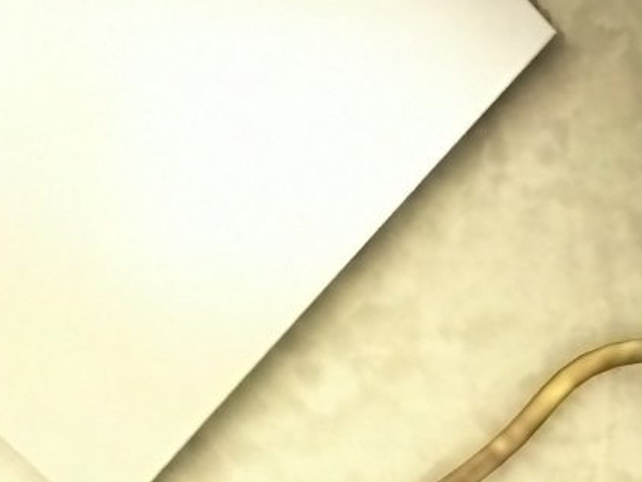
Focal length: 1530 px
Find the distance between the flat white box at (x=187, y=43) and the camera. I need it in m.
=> 0.29 m
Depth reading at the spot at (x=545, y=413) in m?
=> 0.31 m
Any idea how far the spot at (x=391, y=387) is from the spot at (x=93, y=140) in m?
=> 0.08 m
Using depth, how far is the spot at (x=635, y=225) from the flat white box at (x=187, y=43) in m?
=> 0.10 m
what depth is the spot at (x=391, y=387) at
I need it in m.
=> 0.31 m
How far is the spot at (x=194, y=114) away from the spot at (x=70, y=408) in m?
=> 0.06 m
